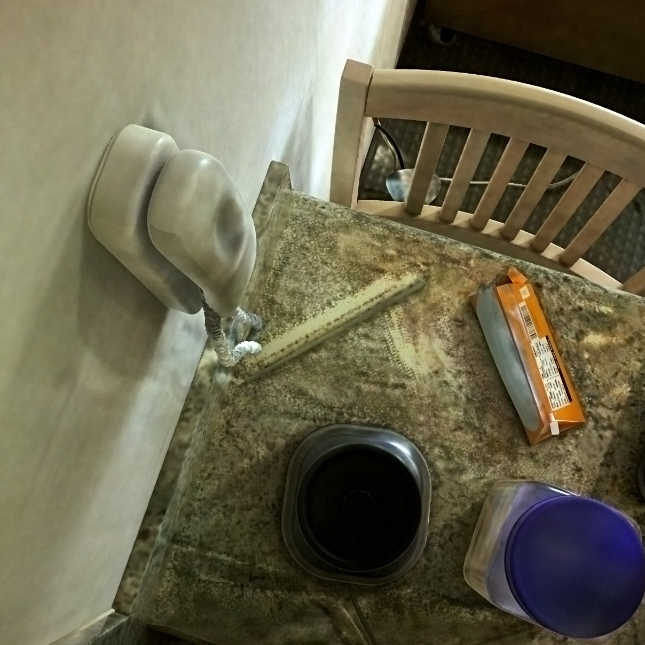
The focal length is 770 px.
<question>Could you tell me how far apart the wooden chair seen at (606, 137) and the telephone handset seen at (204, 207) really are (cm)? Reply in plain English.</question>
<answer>Roughly 58.6 centimetres.</answer>
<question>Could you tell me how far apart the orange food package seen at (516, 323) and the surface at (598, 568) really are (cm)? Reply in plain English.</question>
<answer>Roughly 26.6 centimetres.</answer>
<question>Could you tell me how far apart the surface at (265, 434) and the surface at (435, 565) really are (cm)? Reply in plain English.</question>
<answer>Roughly 22.5 centimetres.</answer>
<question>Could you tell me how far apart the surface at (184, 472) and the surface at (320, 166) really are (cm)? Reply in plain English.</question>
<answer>Roughly 56.0 centimetres.</answer>
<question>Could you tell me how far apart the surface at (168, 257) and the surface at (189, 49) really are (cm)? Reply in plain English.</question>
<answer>Roughly 14.1 centimetres.</answer>
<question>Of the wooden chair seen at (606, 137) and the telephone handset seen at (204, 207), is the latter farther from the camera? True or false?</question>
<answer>false</answer>
